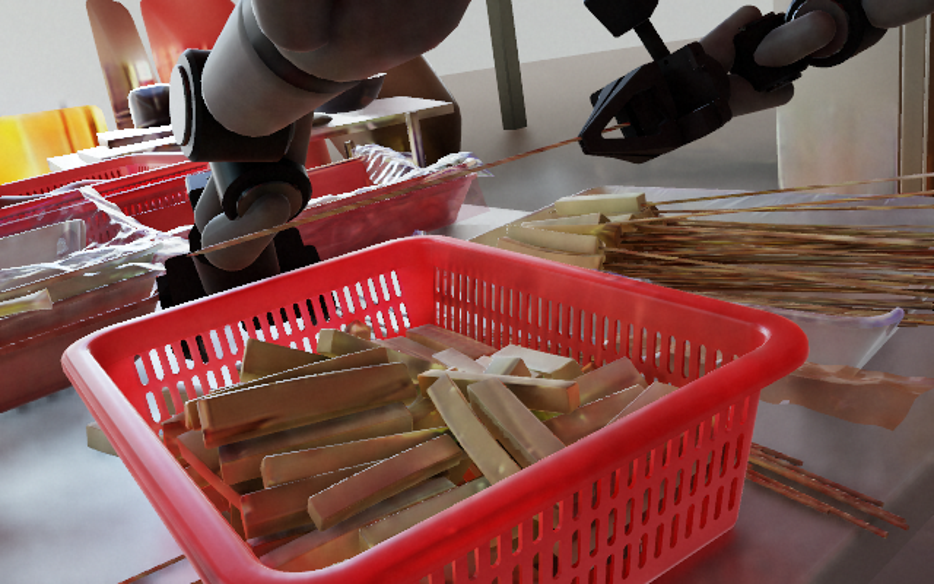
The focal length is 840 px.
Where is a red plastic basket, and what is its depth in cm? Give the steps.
Position in the image: (753, 345)
Endpoints: (87, 409), (757, 409)
Span in pixels = 757 − 87 = 670 px
Actual span ≈ 31.3 cm
Distance = focal length × actual span ÷ span in pixels = 840 × 31.3 ÷ 670 = 39.2 cm
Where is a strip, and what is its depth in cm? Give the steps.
Position in the image: (394, 467)
Endpoints: (311, 517), (456, 444)
Span in pixels = √((456 − 311)² + (517 − 444)²) = 162 px
Actual span ≈ 7.3 cm
Distance = focal length × actual span ÷ span in pixels = 840 × 7.3 ÷ 162 = 37.9 cm
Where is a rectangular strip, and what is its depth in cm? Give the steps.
Position in the image: (245, 421)
Endpoints: (201, 424), (411, 378)
Span in pixels = √((411 − 201)² + (424 − 378)²) = 215 px
Actual span ≈ 10.0 cm
Distance = focal length × actual span ÷ span in pixels = 840 × 10.0 ÷ 215 = 39.1 cm
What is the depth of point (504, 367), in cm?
44.5
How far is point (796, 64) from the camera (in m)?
0.665
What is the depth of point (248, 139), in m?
0.479
